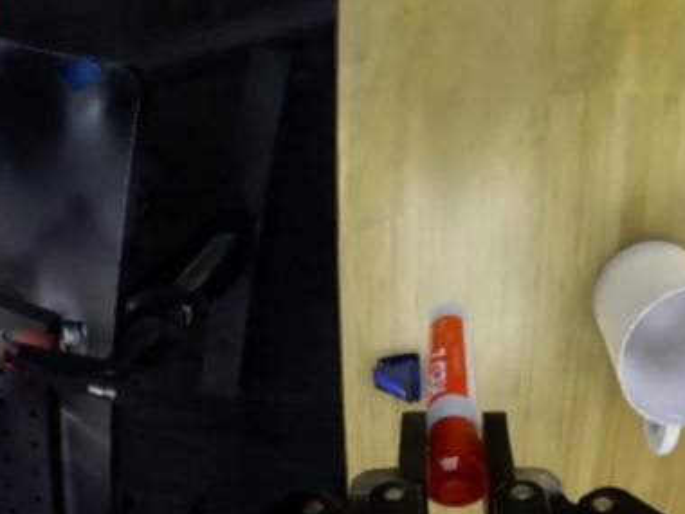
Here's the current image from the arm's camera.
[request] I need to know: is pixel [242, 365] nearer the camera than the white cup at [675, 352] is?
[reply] no
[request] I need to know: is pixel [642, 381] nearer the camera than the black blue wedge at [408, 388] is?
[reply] yes
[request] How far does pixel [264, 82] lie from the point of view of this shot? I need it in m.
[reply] 1.019 m
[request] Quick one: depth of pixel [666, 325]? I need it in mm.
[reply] 344 mm
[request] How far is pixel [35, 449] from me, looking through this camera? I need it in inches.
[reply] 16.9 in
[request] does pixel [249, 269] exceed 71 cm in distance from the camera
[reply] yes
